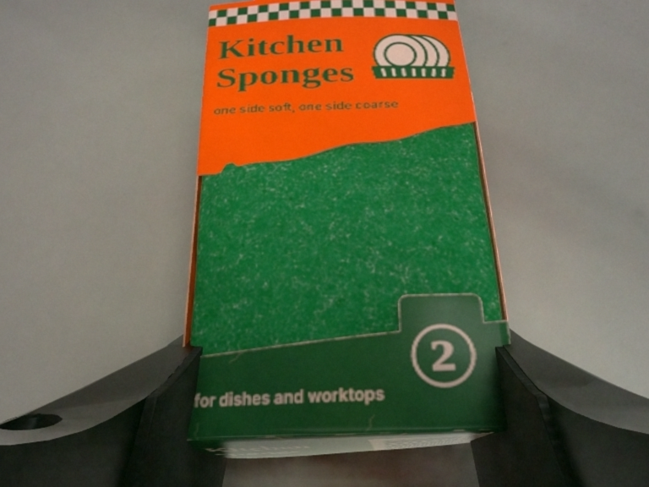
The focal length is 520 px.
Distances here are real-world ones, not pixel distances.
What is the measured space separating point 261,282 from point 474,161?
0.192 ft

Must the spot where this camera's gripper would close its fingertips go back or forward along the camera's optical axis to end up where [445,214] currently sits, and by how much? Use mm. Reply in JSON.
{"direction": "back", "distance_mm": 26}

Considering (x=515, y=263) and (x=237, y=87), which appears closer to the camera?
(x=237, y=87)

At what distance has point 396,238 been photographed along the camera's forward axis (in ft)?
0.38

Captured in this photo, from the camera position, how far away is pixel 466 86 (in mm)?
132

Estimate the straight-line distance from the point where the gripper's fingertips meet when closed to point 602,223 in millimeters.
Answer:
91

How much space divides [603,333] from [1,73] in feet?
0.77

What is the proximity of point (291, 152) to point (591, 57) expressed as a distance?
0.14m

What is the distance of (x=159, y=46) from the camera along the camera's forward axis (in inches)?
8.17

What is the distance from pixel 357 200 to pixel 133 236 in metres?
0.09

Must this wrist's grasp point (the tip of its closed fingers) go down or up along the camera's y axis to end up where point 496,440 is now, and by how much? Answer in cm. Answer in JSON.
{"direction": "down", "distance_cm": 2.8}

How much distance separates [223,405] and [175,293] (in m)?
0.07

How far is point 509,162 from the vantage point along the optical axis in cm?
17.7

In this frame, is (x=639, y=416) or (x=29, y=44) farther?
(x=29, y=44)

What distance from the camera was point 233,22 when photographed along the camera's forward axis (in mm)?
145

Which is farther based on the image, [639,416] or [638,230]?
[638,230]

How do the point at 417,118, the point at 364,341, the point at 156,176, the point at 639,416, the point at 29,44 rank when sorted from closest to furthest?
1. the point at 639,416
2. the point at 364,341
3. the point at 417,118
4. the point at 156,176
5. the point at 29,44

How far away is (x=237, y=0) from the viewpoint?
0.21m

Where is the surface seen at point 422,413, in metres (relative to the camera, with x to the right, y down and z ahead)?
(0.019, 0.033, 0.101)

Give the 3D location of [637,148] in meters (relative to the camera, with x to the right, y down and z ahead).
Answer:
(0.111, -0.034, 0.176)

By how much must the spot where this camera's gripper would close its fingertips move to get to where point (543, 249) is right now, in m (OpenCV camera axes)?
(0.065, -0.012, 0.021)

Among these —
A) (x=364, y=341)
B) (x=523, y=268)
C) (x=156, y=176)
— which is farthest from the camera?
(x=156, y=176)

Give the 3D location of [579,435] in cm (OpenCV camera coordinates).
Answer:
(3.6, 2.7, 7.2)

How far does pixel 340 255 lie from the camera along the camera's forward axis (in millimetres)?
115

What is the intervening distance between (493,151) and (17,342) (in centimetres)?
16.6

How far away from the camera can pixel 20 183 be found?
18.7cm

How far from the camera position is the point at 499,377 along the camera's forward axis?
102mm
